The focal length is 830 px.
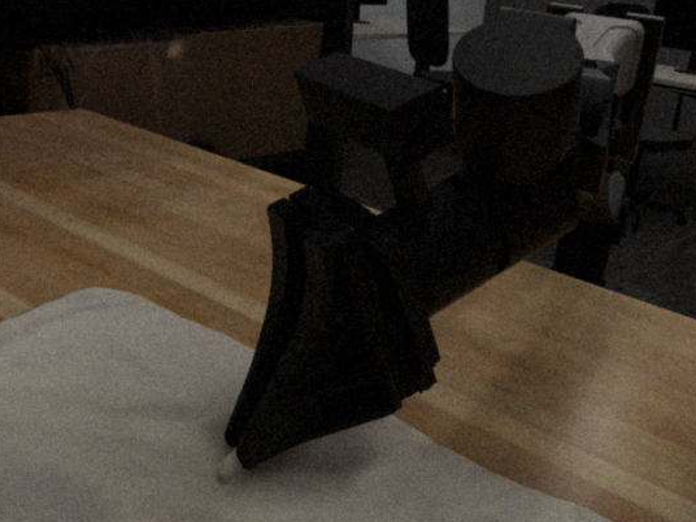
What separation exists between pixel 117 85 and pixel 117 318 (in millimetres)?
1214

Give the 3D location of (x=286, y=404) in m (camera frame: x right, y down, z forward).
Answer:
(-0.029, 0.067, 0.388)

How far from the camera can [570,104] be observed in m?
0.355

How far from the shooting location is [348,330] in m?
0.388

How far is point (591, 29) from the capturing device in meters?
0.579

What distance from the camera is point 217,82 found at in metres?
1.808

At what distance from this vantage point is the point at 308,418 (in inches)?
15.66

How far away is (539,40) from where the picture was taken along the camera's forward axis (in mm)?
363

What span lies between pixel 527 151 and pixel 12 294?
41.6 centimetres

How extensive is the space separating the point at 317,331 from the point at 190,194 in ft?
1.773

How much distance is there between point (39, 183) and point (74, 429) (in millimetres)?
543

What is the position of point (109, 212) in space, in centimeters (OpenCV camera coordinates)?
(-22.6, -4.6, 79.9)

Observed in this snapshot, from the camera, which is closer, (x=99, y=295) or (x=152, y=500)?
(x=152, y=500)

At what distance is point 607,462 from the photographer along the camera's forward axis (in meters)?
0.477

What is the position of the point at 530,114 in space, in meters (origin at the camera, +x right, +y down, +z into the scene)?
(0.078, -0.062, 0.347)

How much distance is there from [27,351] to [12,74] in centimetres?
124.9

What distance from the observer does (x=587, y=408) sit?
21.02 inches

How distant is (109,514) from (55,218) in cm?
47.4

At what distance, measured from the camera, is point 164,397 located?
427 mm
